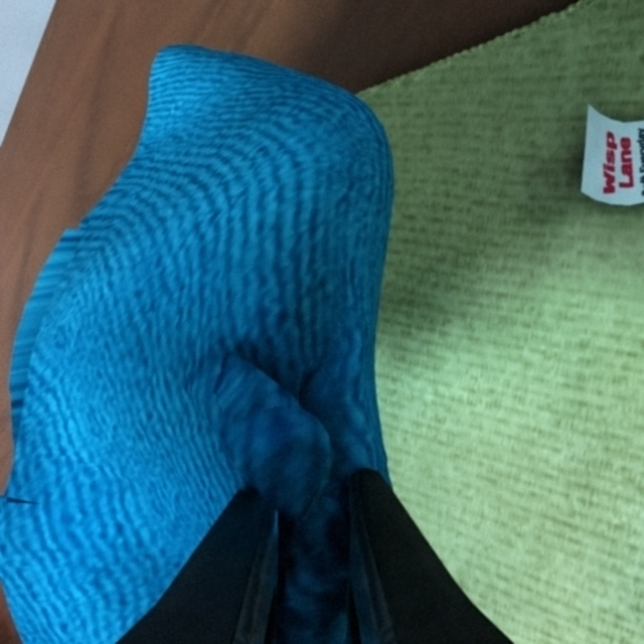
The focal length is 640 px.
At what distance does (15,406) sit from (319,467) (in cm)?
6.5

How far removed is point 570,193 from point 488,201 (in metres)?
0.023

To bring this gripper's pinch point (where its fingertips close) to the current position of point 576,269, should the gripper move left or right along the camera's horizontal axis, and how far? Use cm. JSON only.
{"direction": "right", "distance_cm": 7.1}

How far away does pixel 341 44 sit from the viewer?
9.46 inches

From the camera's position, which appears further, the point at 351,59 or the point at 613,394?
the point at 351,59

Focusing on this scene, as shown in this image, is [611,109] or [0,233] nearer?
[611,109]

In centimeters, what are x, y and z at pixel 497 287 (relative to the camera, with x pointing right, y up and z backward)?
(5.2, 1.0, -18.7)

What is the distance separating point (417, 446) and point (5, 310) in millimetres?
323

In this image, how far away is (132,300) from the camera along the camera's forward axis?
85mm

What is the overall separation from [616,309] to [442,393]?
0.056m

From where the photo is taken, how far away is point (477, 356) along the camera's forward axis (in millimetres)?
191

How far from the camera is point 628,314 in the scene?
168 millimetres

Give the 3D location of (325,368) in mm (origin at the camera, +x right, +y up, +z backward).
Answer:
(0, -6, -83)

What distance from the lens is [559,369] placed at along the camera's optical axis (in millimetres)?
177

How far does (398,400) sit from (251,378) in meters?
0.143

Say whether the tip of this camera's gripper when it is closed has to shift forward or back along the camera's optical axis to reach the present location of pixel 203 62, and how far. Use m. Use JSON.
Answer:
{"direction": "forward", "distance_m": 0.027}

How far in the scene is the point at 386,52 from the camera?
0.228 m

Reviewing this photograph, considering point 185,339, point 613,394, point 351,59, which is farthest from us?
point 351,59

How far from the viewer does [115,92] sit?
334mm

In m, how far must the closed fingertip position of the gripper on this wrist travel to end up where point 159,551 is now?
0.027

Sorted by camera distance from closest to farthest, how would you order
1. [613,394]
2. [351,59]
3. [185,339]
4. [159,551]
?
[185,339] → [159,551] → [613,394] → [351,59]

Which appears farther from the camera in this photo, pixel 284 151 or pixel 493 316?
pixel 493 316

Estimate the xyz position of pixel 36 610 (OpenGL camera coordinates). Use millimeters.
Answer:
(-44, -45, -99)

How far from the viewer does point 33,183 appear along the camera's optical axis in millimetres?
390

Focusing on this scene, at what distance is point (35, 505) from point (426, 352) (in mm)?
132

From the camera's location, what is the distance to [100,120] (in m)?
0.343

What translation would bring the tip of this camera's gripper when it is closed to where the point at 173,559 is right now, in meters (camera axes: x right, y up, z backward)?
(-0.022, -0.011, -0.009)
